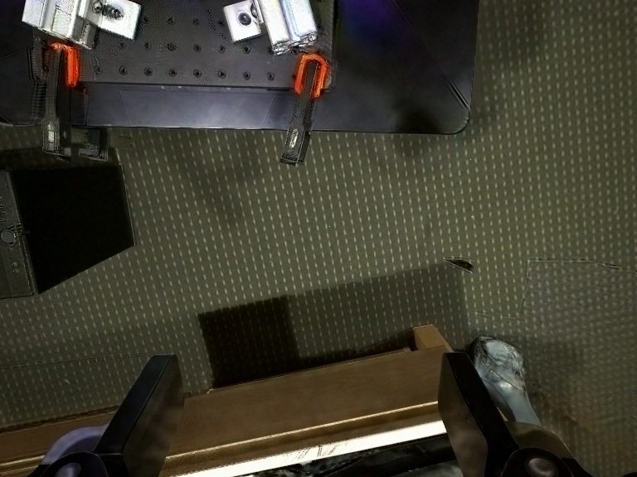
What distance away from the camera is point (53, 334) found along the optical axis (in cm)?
127.8

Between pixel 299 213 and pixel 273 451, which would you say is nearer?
pixel 273 451

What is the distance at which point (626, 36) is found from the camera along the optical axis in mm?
1189

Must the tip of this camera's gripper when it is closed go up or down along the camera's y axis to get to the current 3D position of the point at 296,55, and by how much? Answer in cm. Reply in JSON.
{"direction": "up", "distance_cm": 23.0}

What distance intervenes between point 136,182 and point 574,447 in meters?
1.633

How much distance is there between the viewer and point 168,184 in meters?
1.211

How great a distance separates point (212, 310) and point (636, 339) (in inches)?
52.83

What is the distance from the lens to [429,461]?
2.268 feet

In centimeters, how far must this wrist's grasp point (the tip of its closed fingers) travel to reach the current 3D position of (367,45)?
41.0

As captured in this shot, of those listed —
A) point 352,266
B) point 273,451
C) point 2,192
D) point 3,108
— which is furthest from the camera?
point 352,266

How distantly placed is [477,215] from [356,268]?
39.2 centimetres

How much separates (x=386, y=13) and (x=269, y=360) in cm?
108.8

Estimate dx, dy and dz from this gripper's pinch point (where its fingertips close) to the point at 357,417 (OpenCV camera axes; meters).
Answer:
(0.058, 0.214, 0.458)

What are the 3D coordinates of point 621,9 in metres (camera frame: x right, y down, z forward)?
(0.837, -0.633, 1.175)

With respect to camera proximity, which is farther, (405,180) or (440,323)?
(440,323)

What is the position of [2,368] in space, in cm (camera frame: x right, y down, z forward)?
(-95.8, 39.3, 129.0)

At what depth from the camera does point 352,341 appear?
132.2cm

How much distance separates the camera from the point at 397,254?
4.189ft

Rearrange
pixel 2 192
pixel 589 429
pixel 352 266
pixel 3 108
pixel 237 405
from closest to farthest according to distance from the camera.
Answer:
pixel 3 108 < pixel 237 405 < pixel 2 192 < pixel 352 266 < pixel 589 429

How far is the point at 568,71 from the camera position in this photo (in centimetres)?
120.0

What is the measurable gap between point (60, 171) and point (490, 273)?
117.1 cm

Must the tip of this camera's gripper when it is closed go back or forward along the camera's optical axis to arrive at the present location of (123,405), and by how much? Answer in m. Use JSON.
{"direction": "back", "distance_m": 0.036}

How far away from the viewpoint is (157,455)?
11.0 centimetres

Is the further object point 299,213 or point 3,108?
point 299,213

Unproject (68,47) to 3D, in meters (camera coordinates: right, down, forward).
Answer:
(-0.251, -0.192, 0.428)

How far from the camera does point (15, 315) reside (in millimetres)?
1262

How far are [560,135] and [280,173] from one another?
81.5 centimetres
